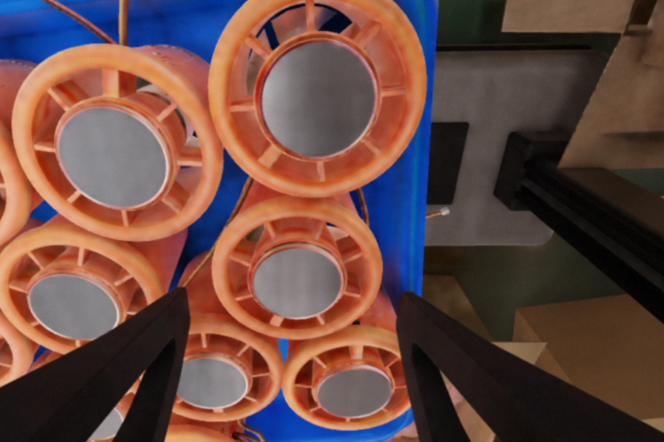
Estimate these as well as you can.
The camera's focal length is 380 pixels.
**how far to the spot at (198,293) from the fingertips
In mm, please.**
approx. 56 millimeters

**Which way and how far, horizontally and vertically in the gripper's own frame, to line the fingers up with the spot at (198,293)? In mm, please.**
left: 39 millimeters; down: 23 millimeters

